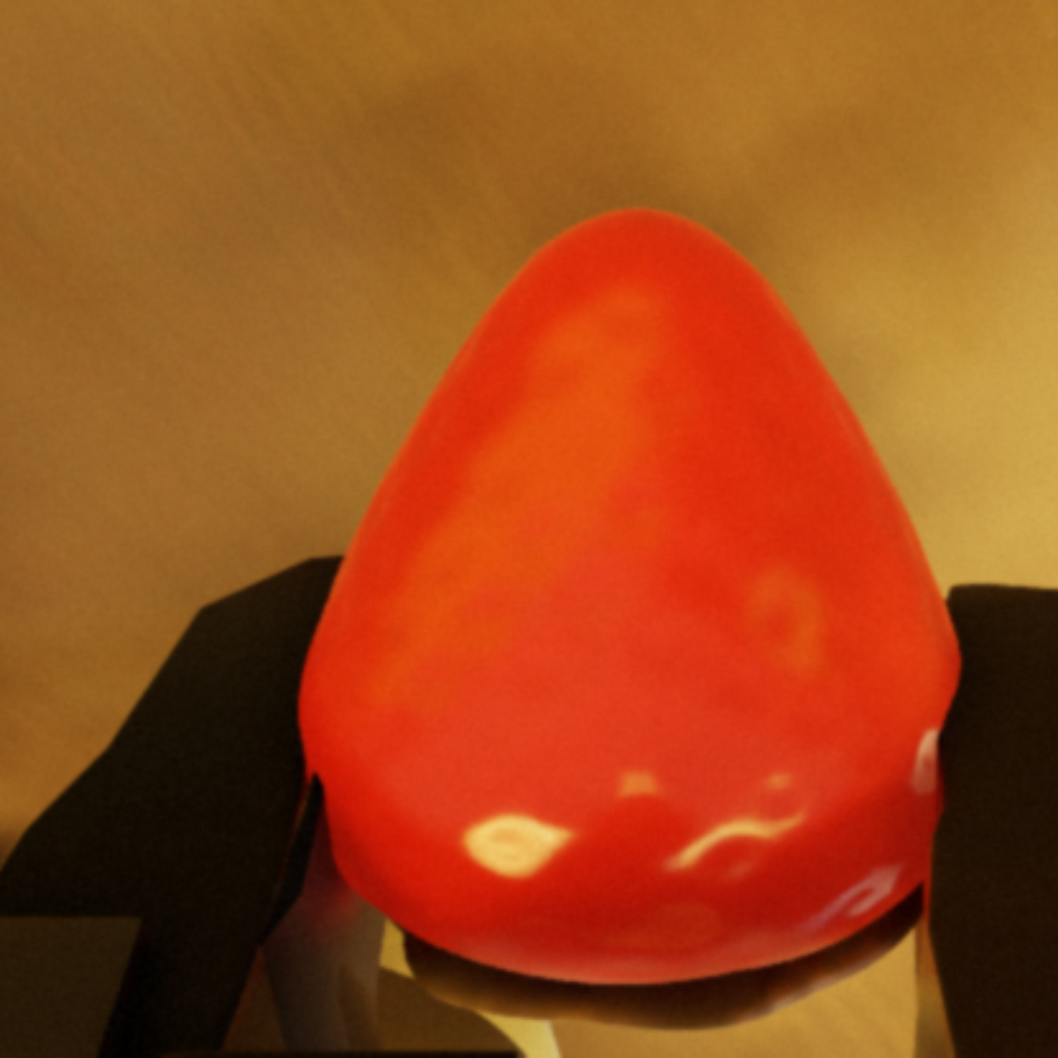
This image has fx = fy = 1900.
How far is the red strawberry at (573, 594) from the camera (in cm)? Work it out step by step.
Physical span ≈ 4.1 cm
Edges: (455, 357), (781, 1009)
Span in pixels = √((781 - 455)² + (1009 - 357)²) = 729 px
Depth = focal length × physical span / span in pixels = 1900 × 4.1 / 729 = 10.7 cm
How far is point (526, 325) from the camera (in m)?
0.11
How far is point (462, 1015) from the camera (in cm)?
16.3
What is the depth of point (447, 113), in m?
0.13
